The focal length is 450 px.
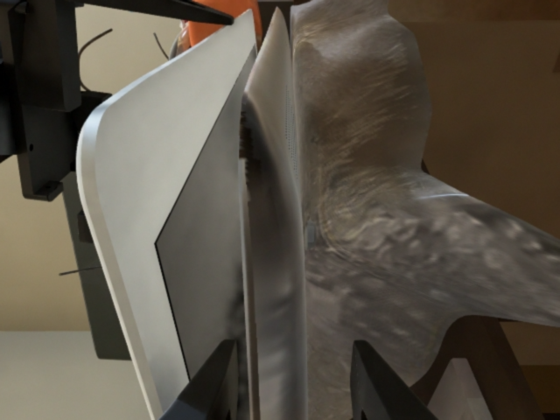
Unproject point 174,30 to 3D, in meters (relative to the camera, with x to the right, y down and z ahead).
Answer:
(-0.304, -0.518, 1.296)

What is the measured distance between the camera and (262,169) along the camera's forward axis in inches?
2.69

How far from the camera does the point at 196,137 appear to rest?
0.137 m

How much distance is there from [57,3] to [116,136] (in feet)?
0.530

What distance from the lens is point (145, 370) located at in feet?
0.273

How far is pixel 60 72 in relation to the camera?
0.210 meters

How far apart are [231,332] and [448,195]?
0.092 metres

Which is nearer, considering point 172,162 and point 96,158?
point 96,158

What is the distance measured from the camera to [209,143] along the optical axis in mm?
154

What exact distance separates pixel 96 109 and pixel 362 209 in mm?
126

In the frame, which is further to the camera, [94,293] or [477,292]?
[94,293]

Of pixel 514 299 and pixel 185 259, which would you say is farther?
pixel 514 299

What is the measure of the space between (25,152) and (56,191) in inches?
1.13

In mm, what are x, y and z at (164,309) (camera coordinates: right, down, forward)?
(-24, 21, 94)

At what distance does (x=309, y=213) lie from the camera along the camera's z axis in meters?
0.208

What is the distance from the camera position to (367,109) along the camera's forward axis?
0.276 m

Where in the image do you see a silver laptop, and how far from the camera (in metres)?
[200,244], 0.129 metres

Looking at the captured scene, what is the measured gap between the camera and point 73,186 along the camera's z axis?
0.827 metres
